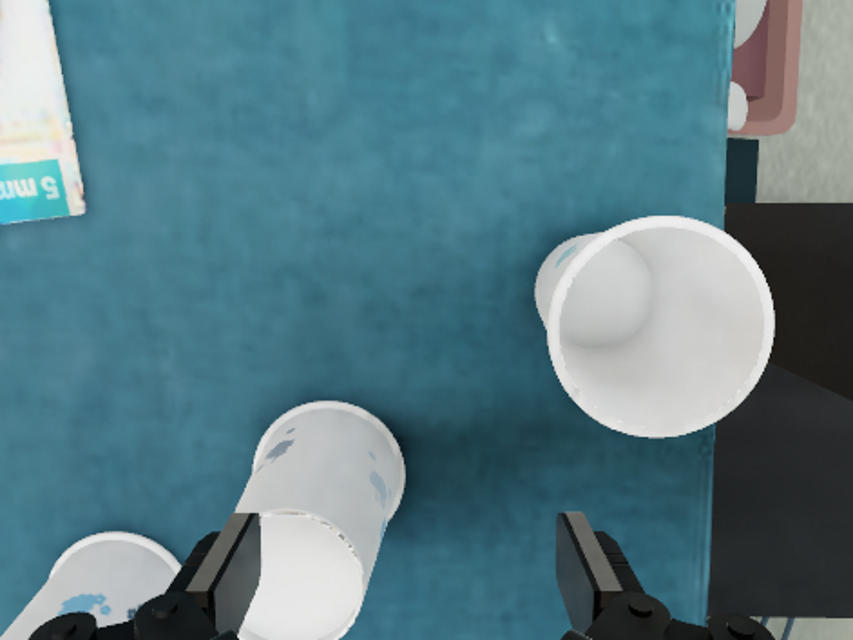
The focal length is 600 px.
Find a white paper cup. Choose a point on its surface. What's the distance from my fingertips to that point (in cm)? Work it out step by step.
Where the fingertips would meet: pixel (408, 531), depth ≈ 17.8 cm
White paper cup: pixel (707, 312), depth ≈ 22.8 cm
Forward = object depth − fingertip depth = 22.8 − 17.8 = 5.0 cm
Right of the fingertips ≈ 11.3 cm
Down from the fingertips ≈ -6.1 cm
Straight-line distance = √(forward² + right² + down²) = √(5.0² + 11.3² + (-6.1)²) = 13.8 cm
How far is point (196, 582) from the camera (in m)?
0.137
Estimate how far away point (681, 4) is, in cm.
26.6
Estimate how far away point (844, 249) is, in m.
0.445
